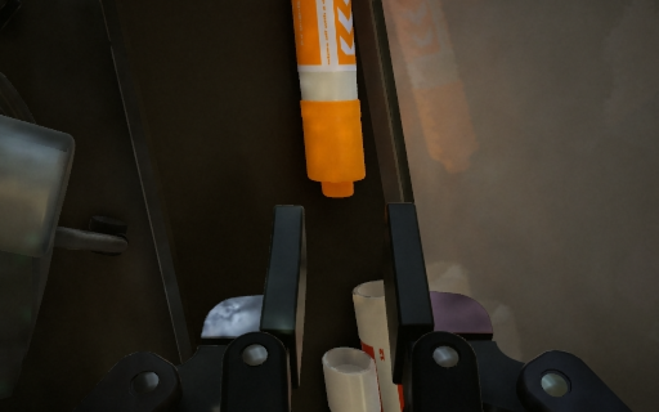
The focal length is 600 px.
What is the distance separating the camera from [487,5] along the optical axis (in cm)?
14.1

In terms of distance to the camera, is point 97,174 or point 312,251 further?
point 97,174

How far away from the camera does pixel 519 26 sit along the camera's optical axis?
13.3cm

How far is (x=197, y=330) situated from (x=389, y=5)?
0.373 ft

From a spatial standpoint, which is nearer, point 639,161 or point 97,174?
point 639,161

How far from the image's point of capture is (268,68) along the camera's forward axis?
0.188 m

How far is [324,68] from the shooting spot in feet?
0.584

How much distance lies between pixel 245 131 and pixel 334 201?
0.038m

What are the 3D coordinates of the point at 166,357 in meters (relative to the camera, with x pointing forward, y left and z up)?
(1.063, 0.289, -0.268)

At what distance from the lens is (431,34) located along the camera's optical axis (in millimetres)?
163

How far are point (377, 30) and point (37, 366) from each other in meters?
0.987

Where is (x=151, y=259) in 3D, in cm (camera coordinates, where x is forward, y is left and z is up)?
(104.3, 31.0, -9.3)

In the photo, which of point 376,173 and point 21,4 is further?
point 21,4

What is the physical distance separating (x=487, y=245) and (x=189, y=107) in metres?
0.094

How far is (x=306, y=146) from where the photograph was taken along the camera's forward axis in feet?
0.604

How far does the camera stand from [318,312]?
7.85 inches

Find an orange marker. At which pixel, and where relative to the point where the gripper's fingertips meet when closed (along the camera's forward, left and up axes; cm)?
(322,28), offset (2.5, 0.6, 5.9)

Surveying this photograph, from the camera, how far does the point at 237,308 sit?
124mm
